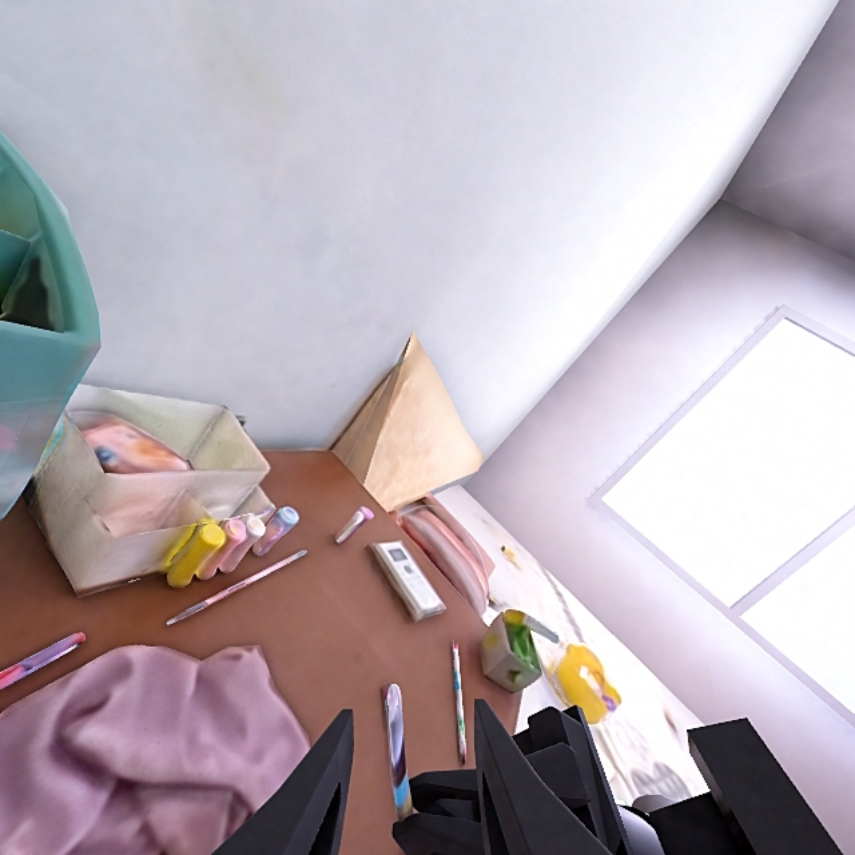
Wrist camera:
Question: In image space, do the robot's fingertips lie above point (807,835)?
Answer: Yes

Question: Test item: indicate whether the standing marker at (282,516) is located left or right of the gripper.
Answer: Left

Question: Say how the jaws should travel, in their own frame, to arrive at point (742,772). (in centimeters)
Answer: Right 12.4 cm; down 5.1 cm; forward 2.9 cm

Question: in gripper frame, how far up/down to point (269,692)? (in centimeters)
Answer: Down 15.7 cm

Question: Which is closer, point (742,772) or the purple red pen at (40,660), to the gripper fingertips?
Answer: Point (742,772)

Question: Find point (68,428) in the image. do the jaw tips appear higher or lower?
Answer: Lower

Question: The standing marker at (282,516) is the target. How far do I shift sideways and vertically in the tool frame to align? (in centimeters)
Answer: Left 15.8 cm; down 4.3 cm

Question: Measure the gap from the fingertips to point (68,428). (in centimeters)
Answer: About 34.0 cm

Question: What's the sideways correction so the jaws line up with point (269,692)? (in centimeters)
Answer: Left 12.9 cm

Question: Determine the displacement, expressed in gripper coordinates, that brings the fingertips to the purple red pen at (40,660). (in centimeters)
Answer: Left 24.5 cm; down 7.8 cm; forward 11.8 cm

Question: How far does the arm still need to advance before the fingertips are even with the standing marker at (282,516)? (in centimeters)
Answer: About 28.7 cm

